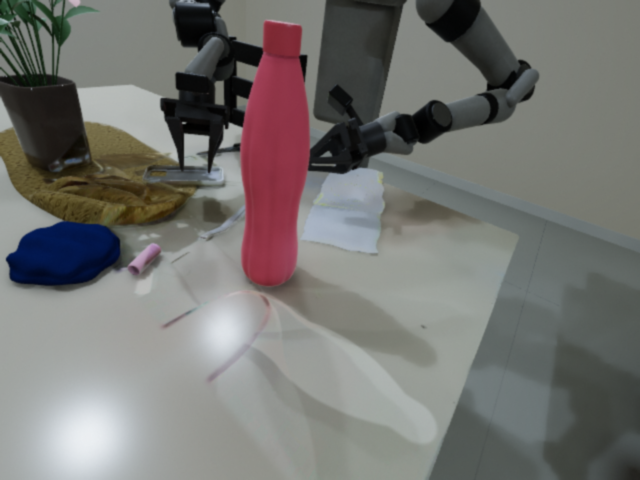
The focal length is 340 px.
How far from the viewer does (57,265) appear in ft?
1.325

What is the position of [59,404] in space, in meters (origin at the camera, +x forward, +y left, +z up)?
(0.298, 0.229, -0.145)

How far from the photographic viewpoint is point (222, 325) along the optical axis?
15.43 inches

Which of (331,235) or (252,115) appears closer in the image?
(252,115)

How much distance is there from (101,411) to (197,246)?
0.253m

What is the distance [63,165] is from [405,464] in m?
0.734

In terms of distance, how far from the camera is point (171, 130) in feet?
1.696

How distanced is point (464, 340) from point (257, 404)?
26.1cm

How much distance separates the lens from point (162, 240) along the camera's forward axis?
508 mm

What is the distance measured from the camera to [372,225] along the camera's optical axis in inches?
24.46

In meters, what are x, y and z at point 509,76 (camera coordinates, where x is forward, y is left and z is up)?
(0.730, -0.409, 0.353)

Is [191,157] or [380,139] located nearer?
[380,139]

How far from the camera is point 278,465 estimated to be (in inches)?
11.04

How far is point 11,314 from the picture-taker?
0.367 metres

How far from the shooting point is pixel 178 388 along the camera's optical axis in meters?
0.323

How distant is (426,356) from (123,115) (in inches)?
39.58
